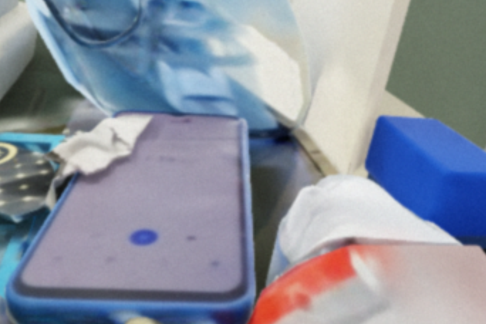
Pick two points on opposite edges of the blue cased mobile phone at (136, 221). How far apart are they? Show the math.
Physical size ≈ 8.0 cm
Opposite edges: (47, 218), (252, 225)
Apparent size = sqrt((252 - 47)^2 + (225 - 218)^2) = 205 px
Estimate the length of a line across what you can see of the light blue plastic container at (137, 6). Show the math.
Physical size ≈ 17.5 cm
Opposite edges: (29, 13), (305, 41)
Apparent size = sqrt((305 - 29)^2 + (41 - 13)^2) = 277 px
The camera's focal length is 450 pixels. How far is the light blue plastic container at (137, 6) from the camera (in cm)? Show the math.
Depth = focal length * physical size / apparent size = 450 * 17.5 / 277 = 28.4 cm
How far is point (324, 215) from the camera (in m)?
0.16
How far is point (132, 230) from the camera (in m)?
0.17
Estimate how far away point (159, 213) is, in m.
0.18
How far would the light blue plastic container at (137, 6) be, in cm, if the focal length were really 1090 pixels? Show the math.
Depth = focal length * physical size / apparent size = 1090 * 17.5 / 277 = 68.9 cm
